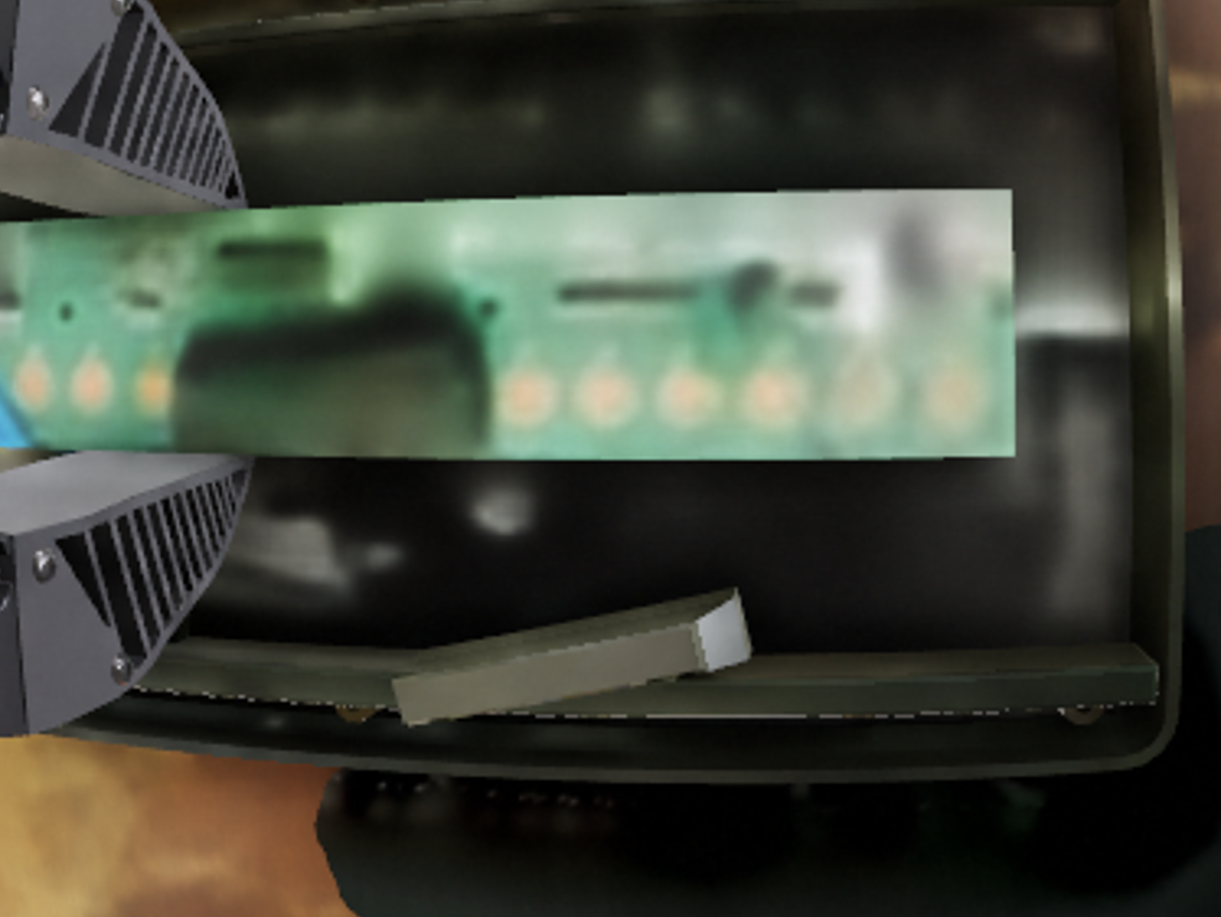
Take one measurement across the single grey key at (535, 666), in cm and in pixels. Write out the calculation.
True size ≈ 5.1 cm
Endpoints: (395, 694), (743, 625)
Size in pixels = √((743 − 395)² + (694 − 625)²) = 355 px
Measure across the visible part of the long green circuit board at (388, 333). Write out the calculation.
True size ≈ 3.5 cm
Endpoints: (381, 202), (396, 456)
Size in pixels = √((396 − 381)² + (456 − 202)²) = 254 px
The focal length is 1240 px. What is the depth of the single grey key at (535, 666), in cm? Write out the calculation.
Depth = focal length × true size ÷ size in pixels = 1240 × 5.1 ÷ 355 = 17.8 cm
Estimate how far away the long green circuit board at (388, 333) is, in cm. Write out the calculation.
Depth = focal length × true size ÷ size in pixels = 1240 × 3.5 ÷ 254 = 17.1 cm
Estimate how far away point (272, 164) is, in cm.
18.5
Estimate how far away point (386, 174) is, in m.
0.183
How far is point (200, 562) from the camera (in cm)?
15.5
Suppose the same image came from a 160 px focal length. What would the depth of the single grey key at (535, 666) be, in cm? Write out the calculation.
Depth = focal length × true size ÷ size in pixels = 160 × 5.1 ÷ 355 = 2.3 cm
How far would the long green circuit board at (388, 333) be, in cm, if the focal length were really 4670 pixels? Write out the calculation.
Depth = focal length × true size ÷ size in pixels = 4670 × 3.5 ÷ 254 = 64.4 cm
